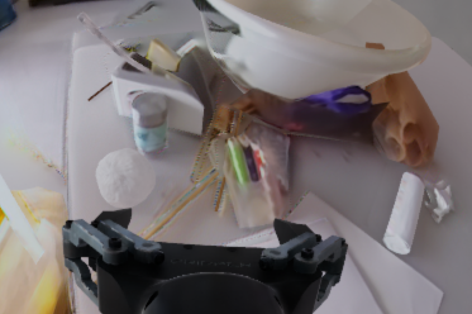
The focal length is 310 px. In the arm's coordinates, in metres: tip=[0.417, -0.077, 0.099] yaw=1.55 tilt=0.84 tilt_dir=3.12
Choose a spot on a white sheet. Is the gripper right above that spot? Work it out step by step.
White sheet: at (410, 309)
Where the gripper would land: (195, 265)
Gap right in the picture ≈ 0.262 m
Gap up in the picture ≈ -0.062 m
Picture right, in the arm's axes = (cos(yaw), sin(yaw)) = (cos(1.55), sin(1.55)) = (0.021, 1.000)
Picture up, in the arm's axes = (-sin(yaw), cos(yaw)) = (-1.000, 0.021)
Move = gap right * picture right + gap up * picture up = 0.262 * (0.021, 1.000) + (-0.062) * (-1.000, 0.021) = (0.068, 0.261) m
Target = tip + move = (0.417, -0.077) + (0.068, 0.261) = (0.485, 0.184) m
Distance to move = sqrt(0.068^2 + 0.261^2) = 0.270 m
Lined up (within 0.02 m)? 0.270 >= 0.02, so no
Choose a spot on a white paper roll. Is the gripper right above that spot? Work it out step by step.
White paper roll: at (399, 227)
Where the gripper would land: (195, 265)
Gap right in the picture ≈ 0.255 m
Gap up in the picture ≈ 0.041 m
Picture right, in the arm's axes = (cos(yaw), sin(yaw)) = (cos(1.55), sin(1.55)) = (0.021, 1.000)
Picture up, in the arm's axes = (-sin(yaw), cos(yaw)) = (-1.000, 0.021)
Move = gap right * picture right + gap up * picture up = 0.255 * (0.021, 1.000) + 0.041 * (-1.000, 0.021) = (-0.036, 0.256) m
Target = tip + move = (0.417, -0.077) + (-0.036, 0.256) = (0.381, 0.179) m
Distance to move = sqrt((-0.036)^2 + 0.256^2) = 0.259 m
Lined up (within 0.02 m)? 0.259 >= 0.02, so no
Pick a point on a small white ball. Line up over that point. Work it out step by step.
Small white ball: at (127, 189)
Where the gripper would land: (195, 265)
Gap right in the picture ≈ -0.078 m
Gap up in the picture ≈ 0.061 m
Picture right, in the arm's axes = (cos(yaw), sin(yaw)) = (cos(1.55), sin(1.55)) = (0.021, 1.000)
Picture up, in the arm's axes = (-sin(yaw), cos(yaw)) = (-1.000, 0.021)
Move = gap right * picture right + gap up * picture up = -0.078 * (0.021, 1.000) + 0.061 * (-1.000, 0.021) = (-0.063, -0.077) m
Target = tip + move = (0.417, -0.077) + (-0.063, -0.077) = (0.354, -0.154) m
Distance to move = sqrt((-0.063)^2 + (-0.077)^2) = 0.099 m
Lined up to begin with (within 0.02 m)? 0.099 >= 0.02, so no
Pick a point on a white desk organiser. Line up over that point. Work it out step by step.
White desk organiser: at (186, 117)
Where the gripper would land: (195, 265)
Gap right in the picture ≈ -0.024 m
Gap up in the picture ≈ 0.193 m
Picture right, in the arm's axes = (cos(yaw), sin(yaw)) = (cos(1.55), sin(1.55)) = (0.021, 1.000)
Picture up, in the arm's axes = (-sin(yaw), cos(yaw)) = (-1.000, 0.021)
Move = gap right * picture right + gap up * picture up = -0.024 * (0.021, 1.000) + 0.193 * (-1.000, 0.021) = (-0.194, -0.020) m
Target = tip + move = (0.417, -0.077) + (-0.194, -0.020) = (0.223, -0.097) m
Distance to move = sqrt((-0.194)^2 + (-0.020)^2) = 0.195 m
Lined up to begin with (within 0.02 m)? 0.195 >= 0.02, so no
